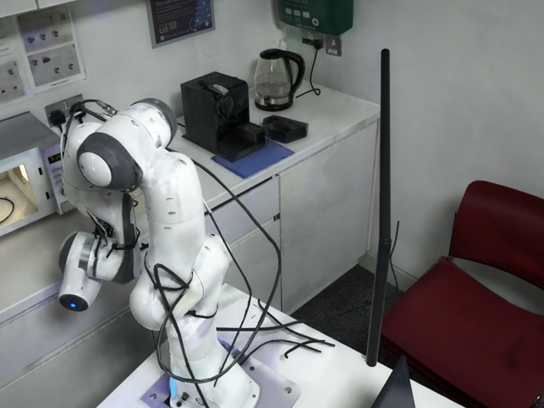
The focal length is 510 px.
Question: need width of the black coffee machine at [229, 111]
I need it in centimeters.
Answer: Around 27 cm across.

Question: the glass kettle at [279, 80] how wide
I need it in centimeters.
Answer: That'd be about 19 cm.

